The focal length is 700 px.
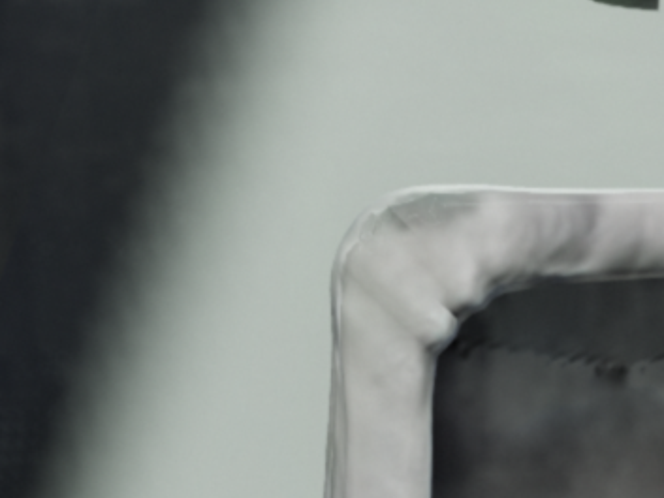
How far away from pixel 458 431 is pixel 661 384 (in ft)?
0.213

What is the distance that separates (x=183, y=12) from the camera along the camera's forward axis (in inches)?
10.38

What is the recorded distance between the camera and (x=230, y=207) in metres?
0.280

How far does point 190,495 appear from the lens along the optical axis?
0.988 ft

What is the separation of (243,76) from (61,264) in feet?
0.330

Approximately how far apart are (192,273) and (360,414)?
16.9 centimetres

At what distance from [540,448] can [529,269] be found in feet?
0.344

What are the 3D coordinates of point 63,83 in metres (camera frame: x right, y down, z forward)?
(-0.099, -0.061, 0.263)

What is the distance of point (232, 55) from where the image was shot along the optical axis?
26.9 centimetres

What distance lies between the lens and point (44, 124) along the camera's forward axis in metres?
0.265

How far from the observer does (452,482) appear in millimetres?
206

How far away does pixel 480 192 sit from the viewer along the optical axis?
0.125m

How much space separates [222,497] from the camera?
0.995ft

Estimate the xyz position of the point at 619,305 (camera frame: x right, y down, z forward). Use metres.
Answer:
(0.085, 0.016, 0.204)

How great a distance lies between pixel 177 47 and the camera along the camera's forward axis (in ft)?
0.872

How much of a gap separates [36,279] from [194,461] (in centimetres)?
9.8

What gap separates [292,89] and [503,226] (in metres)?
0.170

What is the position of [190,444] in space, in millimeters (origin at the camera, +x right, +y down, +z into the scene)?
(-58, 81, 297)
